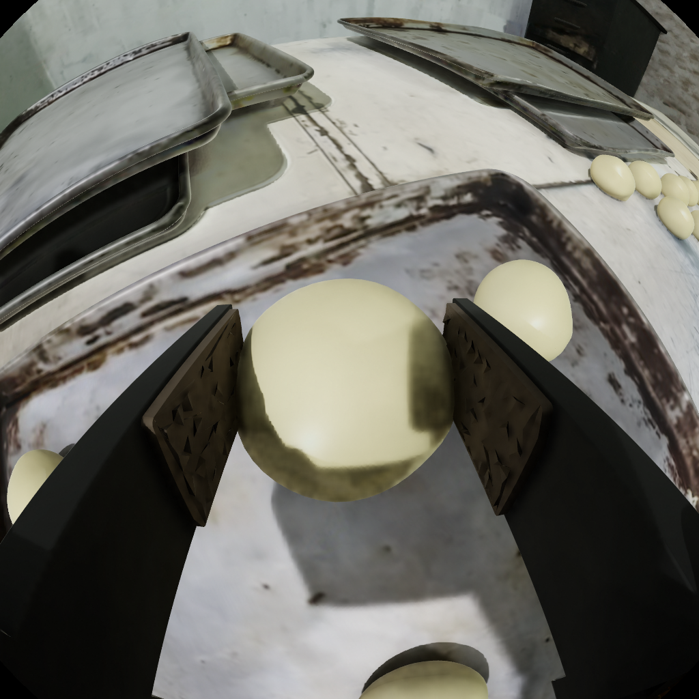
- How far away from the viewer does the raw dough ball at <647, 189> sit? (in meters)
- 0.25 meters
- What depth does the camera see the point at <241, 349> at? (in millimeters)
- 76 millimeters
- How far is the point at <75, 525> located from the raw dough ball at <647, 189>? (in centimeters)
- 52 centimeters
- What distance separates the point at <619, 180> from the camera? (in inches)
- 9 inches
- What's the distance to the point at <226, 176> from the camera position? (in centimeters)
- 24 centimeters
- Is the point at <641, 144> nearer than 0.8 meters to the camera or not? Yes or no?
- yes
